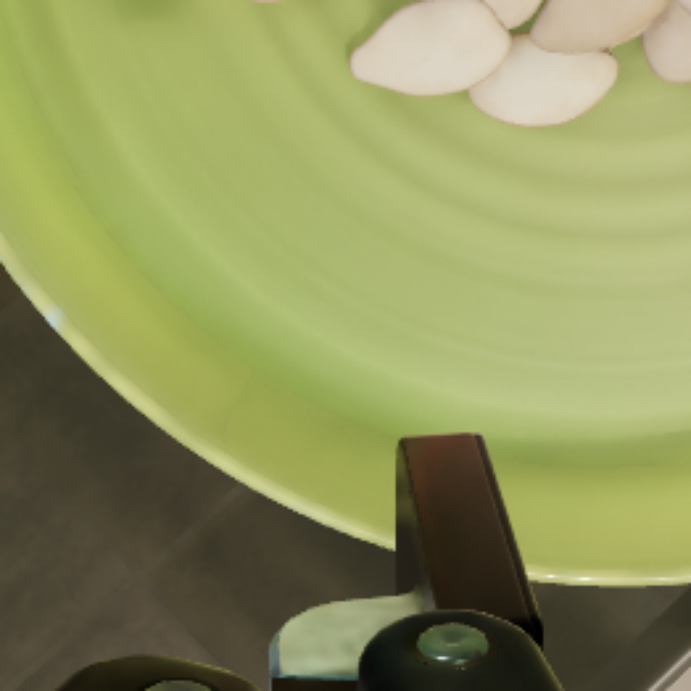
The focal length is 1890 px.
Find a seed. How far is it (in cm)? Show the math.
Location: (418, 43)
Edges: (348, 61), (508, 34)
Size in pixels = sqrt((508 - 348)^2 + (61 - 34)^2) = 162 px
Real size ≈ 2.0 cm
Distance from the camera = focal length * real size / size in pixels = 1890 * 2.0 / 162 = 23.3 cm
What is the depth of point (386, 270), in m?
0.242
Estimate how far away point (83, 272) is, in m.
0.229
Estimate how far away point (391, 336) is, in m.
0.244
